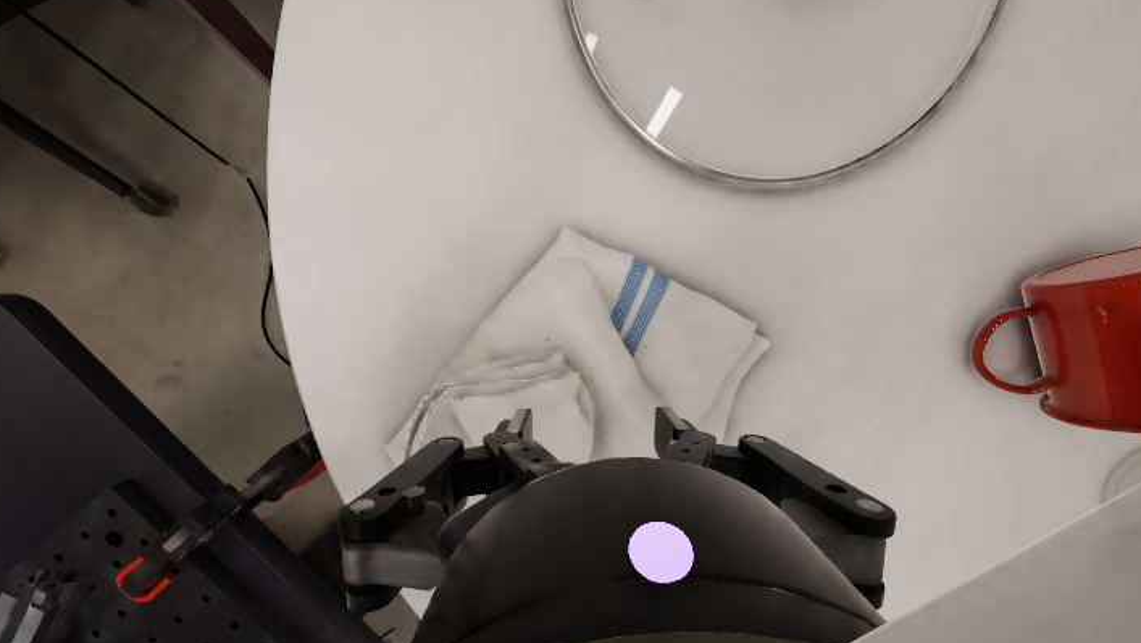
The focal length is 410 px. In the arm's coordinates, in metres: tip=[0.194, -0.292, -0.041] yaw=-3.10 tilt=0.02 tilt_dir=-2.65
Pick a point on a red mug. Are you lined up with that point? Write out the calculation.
Red mug: at (1124, 370)
Going straight down, the gripper lands at: (587, 398)
Gap right in the image ≈ 0.272 m
Gap up in the image ≈ 0.025 m
Image right, in the arm's axes = (cos(yaw), sin(yaw)) = (cos(-3.10), sin(-3.10)) = (-0.999, -0.042)
Image up, in the arm's axes = (-sin(yaw), cos(yaw)) = (0.042, -0.999)
Move = gap right × image right + gap up × image up = 0.272 × (-0.999, -0.042) + 0.025 × (0.042, -0.999) = (-0.271, -0.036) m
Goal = tip + move = (0.194, -0.292) + (-0.271, -0.036) = (-0.077, -0.328) m
Length of the move = √((-0.271)² + (-0.036)²) = 0.273 m
Lined up (within 0.02 m)? 0.273 ≥ 0.02, so no
